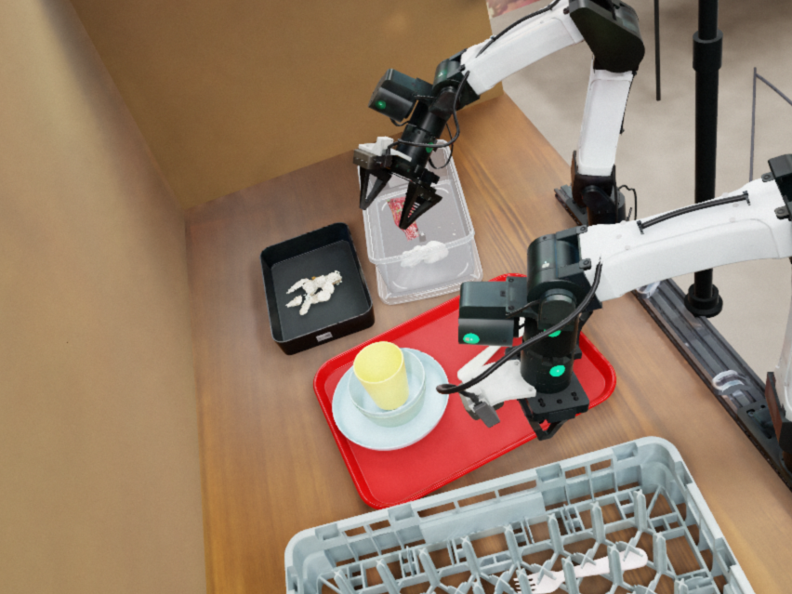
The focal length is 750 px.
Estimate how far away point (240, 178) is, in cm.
172.3
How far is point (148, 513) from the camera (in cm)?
92.2
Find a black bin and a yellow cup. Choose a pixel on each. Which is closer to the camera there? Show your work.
Black bin: at (276, 264), depth: about 150.1 cm
Yellow cup: at (381, 364), depth: about 115.7 cm
Compare the depths: 115.7 < 150.1
Closer to the camera: yellow cup
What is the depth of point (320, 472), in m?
1.113
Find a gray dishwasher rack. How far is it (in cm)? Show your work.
Location: (664, 468)
Edges: (284, 563), (738, 563)
Size in the image = 738 - 284 = 454 px
Real size: about 51.9 cm
Distance = focal length * real size / size in the image = 750 * 51.9 / 454 = 85.7 cm
